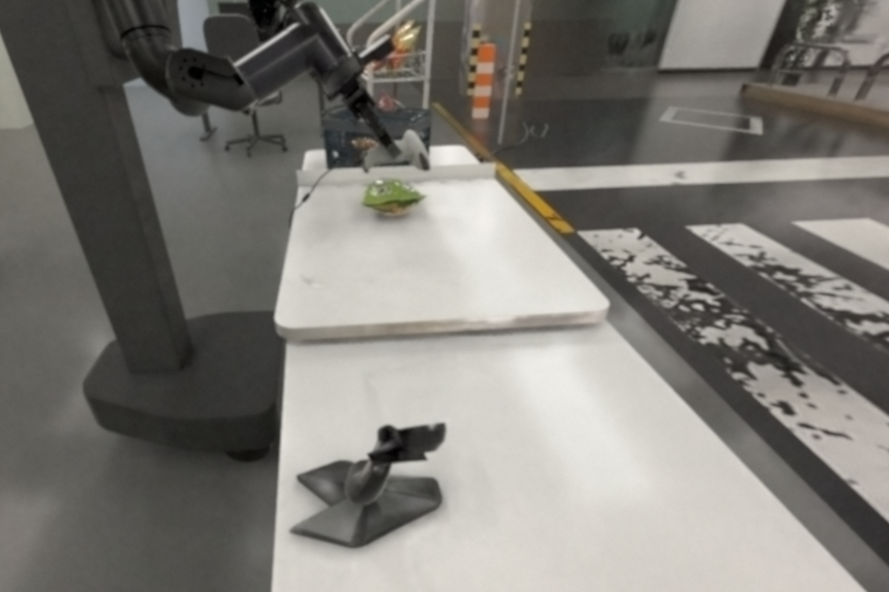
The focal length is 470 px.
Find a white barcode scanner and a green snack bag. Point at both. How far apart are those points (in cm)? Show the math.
White barcode scanner: pixel (370, 156), depth ~ 109.6 cm
Green snack bag: pixel (388, 193), depth ~ 111.9 cm
Difference in the image plane ~ 9.0 cm
Depth difference = 111.9 - 109.6 = 2.3 cm
Total distance = sqrt(difference in the image plane**2 + depth difference**2) = sqrt(9.0**2 + 2.3**2) = 9.3 cm
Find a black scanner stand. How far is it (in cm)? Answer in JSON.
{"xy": [350, 493], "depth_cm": 49.4}
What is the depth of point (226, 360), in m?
1.493
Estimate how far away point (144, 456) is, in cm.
153.4
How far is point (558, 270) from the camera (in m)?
0.943
